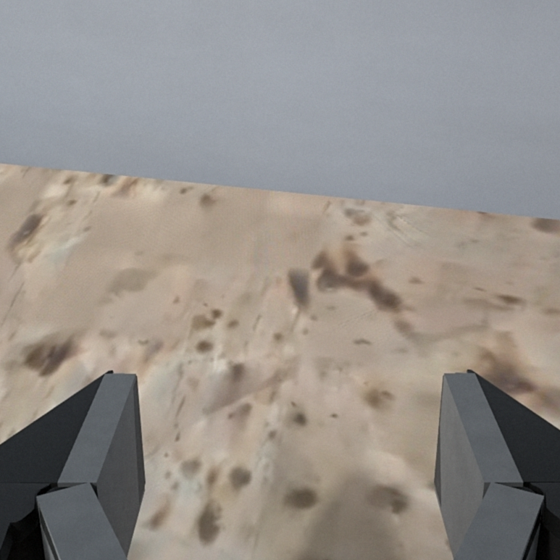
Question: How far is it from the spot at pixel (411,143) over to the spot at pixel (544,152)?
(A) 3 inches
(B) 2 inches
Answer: (B)

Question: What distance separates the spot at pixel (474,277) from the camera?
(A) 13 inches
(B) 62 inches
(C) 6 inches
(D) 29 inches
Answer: (A)

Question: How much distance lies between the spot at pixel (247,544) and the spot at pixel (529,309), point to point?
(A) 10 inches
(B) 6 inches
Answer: (B)

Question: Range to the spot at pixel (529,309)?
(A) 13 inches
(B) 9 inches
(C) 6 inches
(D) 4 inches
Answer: (A)

